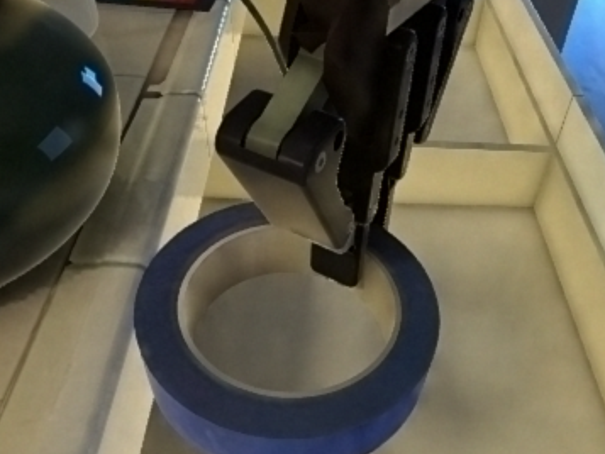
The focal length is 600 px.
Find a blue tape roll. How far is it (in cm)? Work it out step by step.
Location: (346, 422)
Edge pixels: (133, 316), (429, 367)
Apparent size = sqrt((429 - 133)^2 + (367 - 316)^2) = 300 px
True size ≈ 10.1 cm
Distance from the camera = focal length * true size / apparent size = 600 * 10.1 / 300 = 20.2 cm
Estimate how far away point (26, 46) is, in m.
0.25
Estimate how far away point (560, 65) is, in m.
0.59
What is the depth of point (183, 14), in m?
0.49
